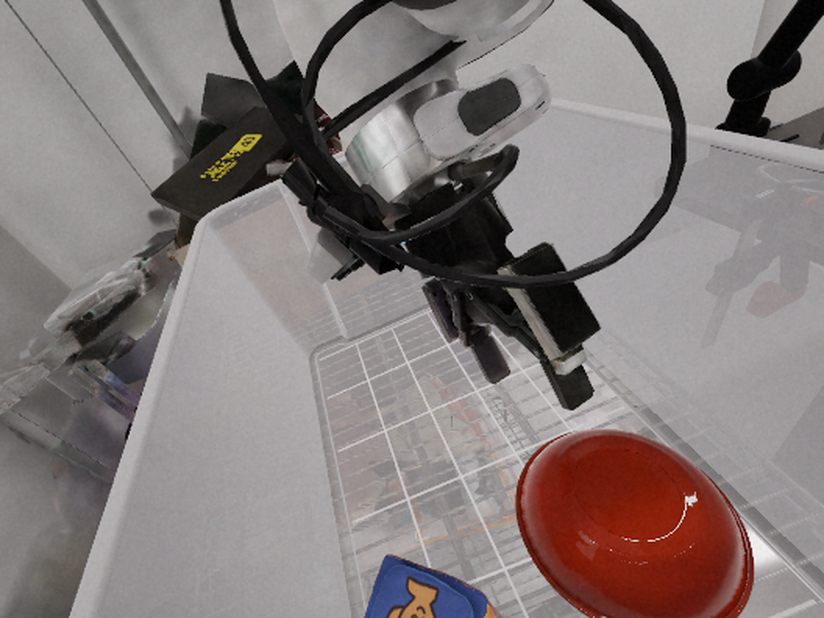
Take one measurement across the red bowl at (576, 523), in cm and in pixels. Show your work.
Actual size ≈ 13.9 cm
Edge pixels: (569, 602), (701, 469)
Apparent size = √((701 − 569)² + (602 − 469)²) = 187 px
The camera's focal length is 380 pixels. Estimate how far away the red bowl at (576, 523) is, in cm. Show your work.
Depth = focal length × actual size / apparent size = 380 × 13.9 / 187 = 28.2 cm
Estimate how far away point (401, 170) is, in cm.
22.8
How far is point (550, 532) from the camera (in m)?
0.290
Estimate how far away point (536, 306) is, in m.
0.204
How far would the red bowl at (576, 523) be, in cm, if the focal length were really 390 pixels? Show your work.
Depth = focal length × actual size / apparent size = 390 × 13.9 / 187 = 29.0 cm
